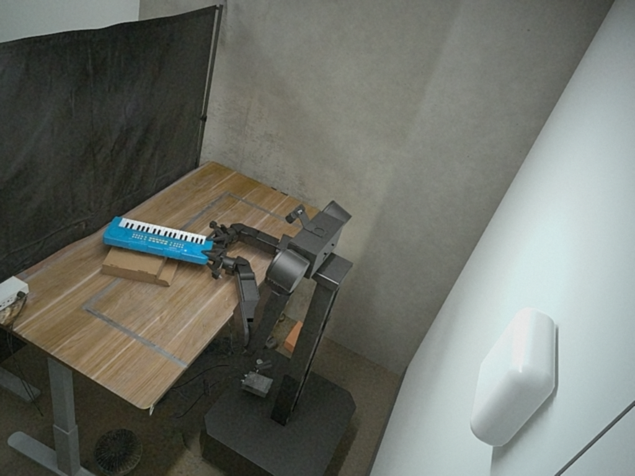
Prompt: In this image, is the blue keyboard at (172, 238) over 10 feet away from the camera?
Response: no

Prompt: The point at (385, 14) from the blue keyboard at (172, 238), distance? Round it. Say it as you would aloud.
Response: four feet

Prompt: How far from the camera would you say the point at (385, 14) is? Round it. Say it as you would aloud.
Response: seven feet

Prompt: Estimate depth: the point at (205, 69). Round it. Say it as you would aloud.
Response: eight feet

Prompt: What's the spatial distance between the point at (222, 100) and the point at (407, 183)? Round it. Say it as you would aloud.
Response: four feet

